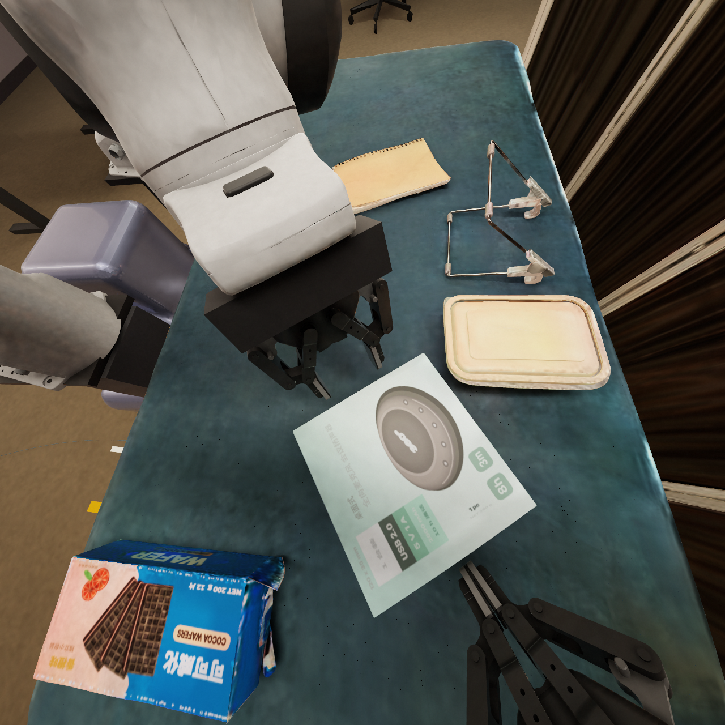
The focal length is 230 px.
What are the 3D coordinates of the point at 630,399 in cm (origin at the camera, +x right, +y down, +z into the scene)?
(35.0, 4.8, 30.2)

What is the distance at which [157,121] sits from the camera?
89 millimetres

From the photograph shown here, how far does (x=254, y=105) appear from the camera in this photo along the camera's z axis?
96 mm

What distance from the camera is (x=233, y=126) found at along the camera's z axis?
94 mm

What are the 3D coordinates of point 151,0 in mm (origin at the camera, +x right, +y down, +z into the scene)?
(-67, -115, 74)

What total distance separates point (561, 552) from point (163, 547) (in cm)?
46.8

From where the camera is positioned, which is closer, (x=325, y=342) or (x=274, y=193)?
(x=274, y=193)

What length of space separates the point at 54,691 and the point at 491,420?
593 mm

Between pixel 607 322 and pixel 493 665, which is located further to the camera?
pixel 607 322

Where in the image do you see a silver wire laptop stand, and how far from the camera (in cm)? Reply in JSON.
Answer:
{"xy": [536, 265], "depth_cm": 33.1}

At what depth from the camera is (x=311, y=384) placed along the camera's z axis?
246mm

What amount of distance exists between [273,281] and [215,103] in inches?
2.66

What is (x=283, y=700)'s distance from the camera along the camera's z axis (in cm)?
23.8

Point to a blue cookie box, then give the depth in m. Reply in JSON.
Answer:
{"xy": [195, 606], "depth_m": 0.228}

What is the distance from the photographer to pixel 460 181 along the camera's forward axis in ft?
1.513

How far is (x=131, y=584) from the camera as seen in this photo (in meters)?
0.240

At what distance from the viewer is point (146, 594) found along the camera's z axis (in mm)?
236

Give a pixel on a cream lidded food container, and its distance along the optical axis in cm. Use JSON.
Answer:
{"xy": [546, 386], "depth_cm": 26.9}

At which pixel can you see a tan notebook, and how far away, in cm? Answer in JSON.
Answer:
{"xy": [412, 162], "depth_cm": 48.2}

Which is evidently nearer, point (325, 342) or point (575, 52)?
point (325, 342)

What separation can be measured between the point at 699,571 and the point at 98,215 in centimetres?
140.1
